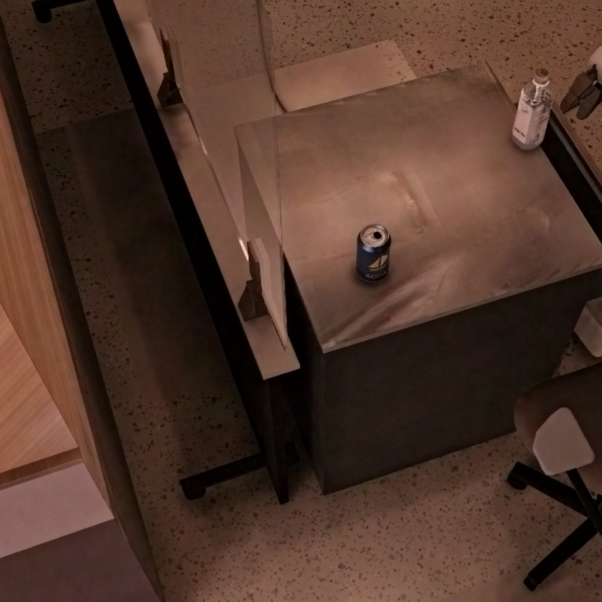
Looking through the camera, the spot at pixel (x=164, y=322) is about 2.8 metres away.
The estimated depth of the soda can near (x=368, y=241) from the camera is 1.8 metres.
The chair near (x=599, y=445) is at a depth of 2.1 metres.
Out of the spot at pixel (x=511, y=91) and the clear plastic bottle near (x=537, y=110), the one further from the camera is the spot at pixel (x=511, y=91).
